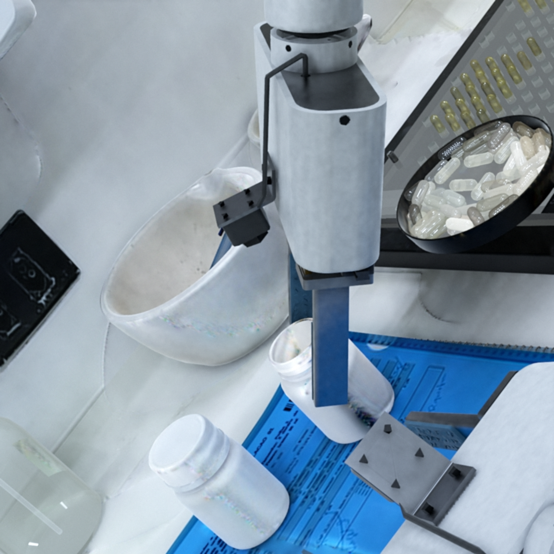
Query: Measure how much further back the spot at [111, 523] is relative to the spot at [530, 337]. Tell me briefly.
Result: Around 14 cm, I think.
Query: Measure how much further back the spot at [299, 526] is relative to the spot at [295, 186]. Tell me briefly.
Result: Around 12 cm, I think.
Query: Measure how much further back the spot at [124, 390] is relative to the spot at [398, 397]. Tell me briefly.
Result: Around 26 cm, I think.
Query: Measure how much further back the spot at [97, 303] is relative to the capsule shell located at [476, 140]. Tell me briefly.
Result: Around 24 cm, I think.
